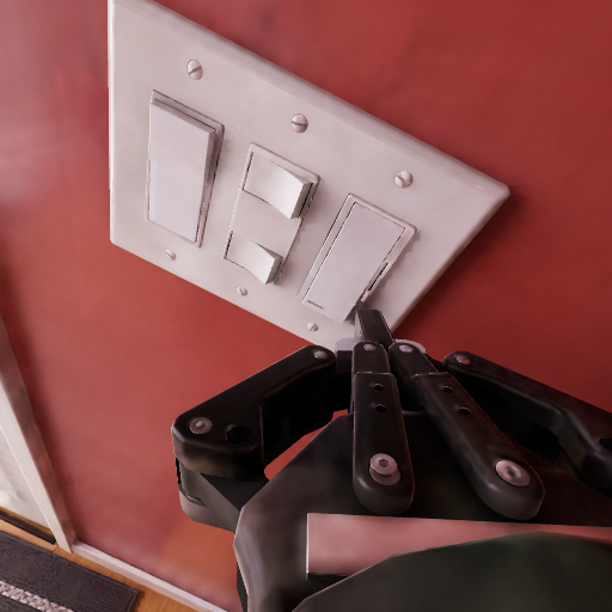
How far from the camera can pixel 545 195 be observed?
0.136m

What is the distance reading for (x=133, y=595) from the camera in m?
0.909

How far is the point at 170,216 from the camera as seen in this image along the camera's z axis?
0.595ft

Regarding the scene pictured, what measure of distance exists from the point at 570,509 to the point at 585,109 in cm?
12.3

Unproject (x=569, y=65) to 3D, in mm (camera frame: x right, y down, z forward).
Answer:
(84, -77, 112)

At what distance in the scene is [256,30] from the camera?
5.13 inches

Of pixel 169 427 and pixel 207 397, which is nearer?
pixel 207 397

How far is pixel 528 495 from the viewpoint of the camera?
0.066 meters

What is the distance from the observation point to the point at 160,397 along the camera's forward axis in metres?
0.321

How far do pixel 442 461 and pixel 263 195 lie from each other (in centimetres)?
12.8

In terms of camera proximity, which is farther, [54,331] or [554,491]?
[54,331]

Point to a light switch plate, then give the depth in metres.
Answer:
(401,184), 0.141 metres

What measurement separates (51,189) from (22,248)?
0.071 metres

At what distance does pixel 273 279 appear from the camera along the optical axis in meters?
0.189

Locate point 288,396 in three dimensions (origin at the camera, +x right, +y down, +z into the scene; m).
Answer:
(-0.005, 0.027, 0.106)

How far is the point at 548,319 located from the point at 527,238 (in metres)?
0.046

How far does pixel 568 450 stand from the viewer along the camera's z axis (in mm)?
92

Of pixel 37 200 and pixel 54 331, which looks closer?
pixel 37 200
